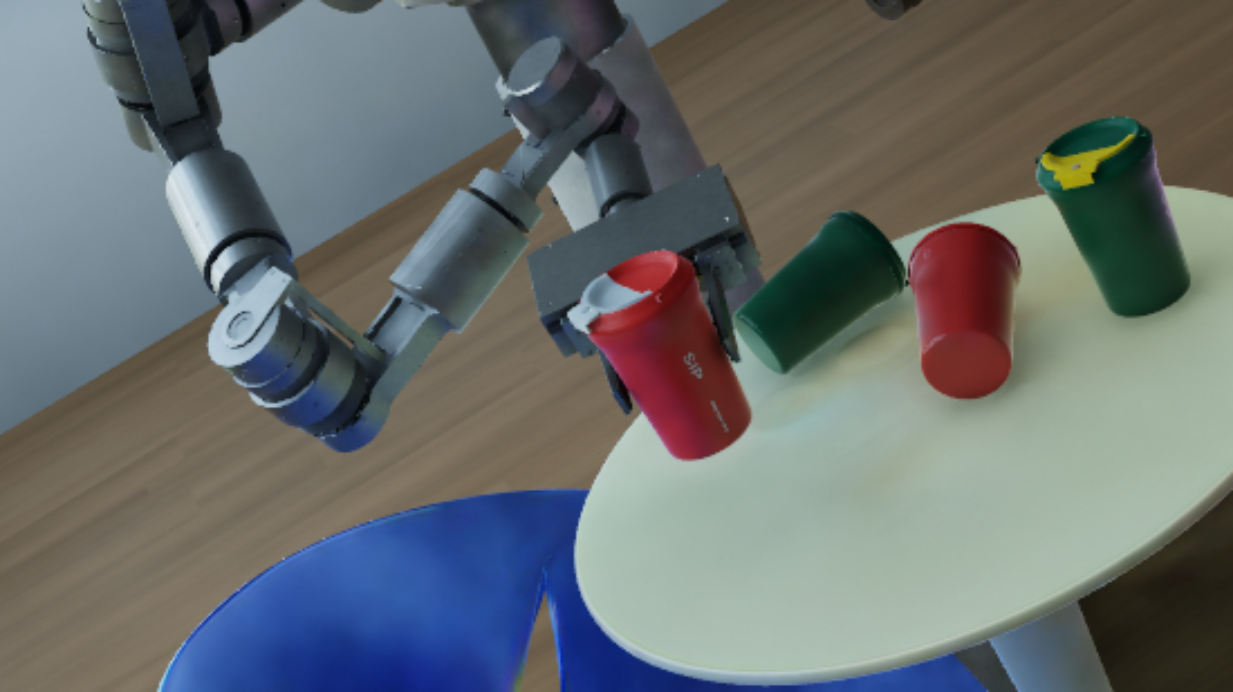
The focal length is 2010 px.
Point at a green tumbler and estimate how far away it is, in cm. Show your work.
Pixel: (1128, 220)
Opposite edges: (1083, 259), (1174, 221)
Apparent size = sqrt((1174 - 1083)**2 + (259 - 221)**2) = 99 px
Actual size ~ 7.2 cm
Depth = focal length * actual size / apparent size = 2010 * 7.2 / 99 = 146.2 cm
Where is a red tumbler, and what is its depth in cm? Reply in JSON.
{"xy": [702, 417], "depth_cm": 139.9}
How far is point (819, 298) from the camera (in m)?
1.647
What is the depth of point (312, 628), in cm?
161.9
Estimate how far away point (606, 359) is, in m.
1.429
